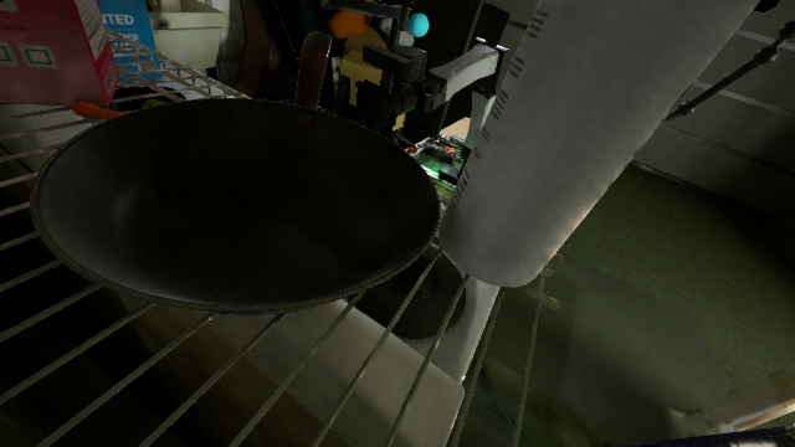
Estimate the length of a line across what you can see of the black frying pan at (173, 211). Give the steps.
Real size ~ 20.5 cm
Opposite edges: (77, 273), (388, 139)
Size in the image = sqrt((388 - 77)**2 + (273 - 139)**2) = 339 px
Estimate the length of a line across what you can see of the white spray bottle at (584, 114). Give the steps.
Real size ~ 7.6 cm
Opposite edges: (514, 57), (635, 155)
Size in the image = sqrt((635 - 514)**2 + (155 - 57)**2) = 156 px
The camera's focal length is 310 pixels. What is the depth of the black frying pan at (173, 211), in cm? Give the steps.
Distance from the camera = focal length * real size / size in the image = 310 * 20.5 / 339 = 18.7 cm
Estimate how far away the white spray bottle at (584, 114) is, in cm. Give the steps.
Distance from the camera = focal length * real size / size in the image = 310 * 7.6 / 156 = 15.1 cm
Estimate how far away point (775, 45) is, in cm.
67.9
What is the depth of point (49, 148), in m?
0.209
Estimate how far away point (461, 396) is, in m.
0.378
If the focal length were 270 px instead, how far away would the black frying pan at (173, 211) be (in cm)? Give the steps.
Distance from the camera = focal length * real size / size in the image = 270 * 20.5 / 339 = 16.3 cm
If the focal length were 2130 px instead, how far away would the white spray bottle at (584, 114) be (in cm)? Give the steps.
Distance from the camera = focal length * real size / size in the image = 2130 * 7.6 / 156 = 103.8 cm
